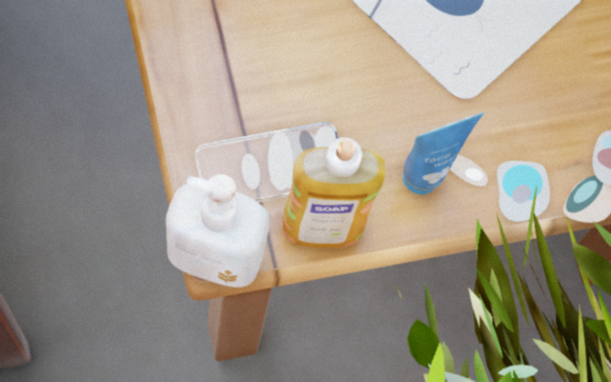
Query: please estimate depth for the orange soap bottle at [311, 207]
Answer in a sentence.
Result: Seen from the camera, the orange soap bottle at [311, 207] lies at a depth of 4.3 feet.
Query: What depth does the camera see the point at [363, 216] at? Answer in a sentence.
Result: From where the picture was taken, the point at [363, 216] is about 4.4 feet away.
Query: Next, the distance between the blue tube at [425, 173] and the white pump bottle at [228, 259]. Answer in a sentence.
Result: The direct distance between the blue tube at [425, 173] and the white pump bottle at [228, 259] works out to 0.7 feet.
